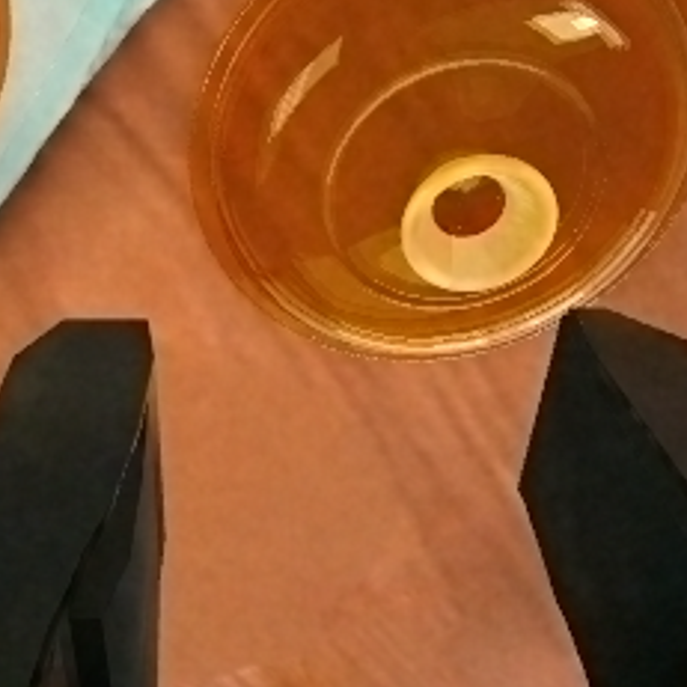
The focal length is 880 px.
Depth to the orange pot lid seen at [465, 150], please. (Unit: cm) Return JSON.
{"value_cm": 13.8}
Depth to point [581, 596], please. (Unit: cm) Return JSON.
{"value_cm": 8.3}
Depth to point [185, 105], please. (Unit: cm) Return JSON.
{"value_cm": 14.4}
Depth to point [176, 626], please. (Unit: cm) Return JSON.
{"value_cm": 23.4}
